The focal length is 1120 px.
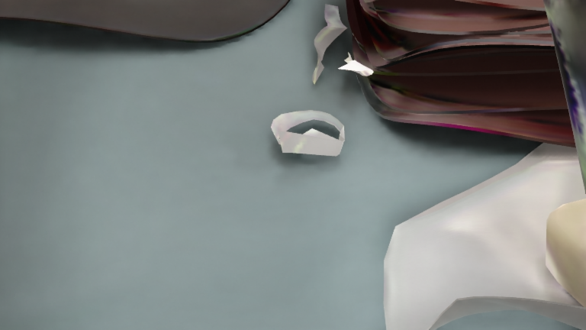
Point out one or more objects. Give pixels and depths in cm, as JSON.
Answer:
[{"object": "short white strip", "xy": [363, 69], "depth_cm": 65.5}, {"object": "wavy white strip", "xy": [323, 43], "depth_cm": 71.9}]

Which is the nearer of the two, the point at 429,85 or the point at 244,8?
the point at 429,85

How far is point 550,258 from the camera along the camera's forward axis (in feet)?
1.651

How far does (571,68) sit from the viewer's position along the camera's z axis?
0.417 meters

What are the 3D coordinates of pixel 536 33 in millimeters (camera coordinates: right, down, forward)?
(129, -69, 592)

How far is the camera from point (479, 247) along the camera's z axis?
1.742 ft

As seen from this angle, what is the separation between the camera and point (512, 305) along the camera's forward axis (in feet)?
1.516

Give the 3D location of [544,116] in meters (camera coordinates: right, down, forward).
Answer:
(0.137, -0.026, 0.612)

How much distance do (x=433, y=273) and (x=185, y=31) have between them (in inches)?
12.19

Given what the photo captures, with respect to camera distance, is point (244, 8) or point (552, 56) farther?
point (244, 8)

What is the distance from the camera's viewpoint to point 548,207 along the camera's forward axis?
1.822 feet

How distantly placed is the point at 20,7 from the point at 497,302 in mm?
466

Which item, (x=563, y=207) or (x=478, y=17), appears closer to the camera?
(x=563, y=207)

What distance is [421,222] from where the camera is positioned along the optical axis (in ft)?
1.822

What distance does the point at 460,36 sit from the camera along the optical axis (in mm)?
612

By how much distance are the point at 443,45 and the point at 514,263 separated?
5.72 inches

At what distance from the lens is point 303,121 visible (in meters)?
0.651

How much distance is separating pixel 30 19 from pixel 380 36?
261 mm
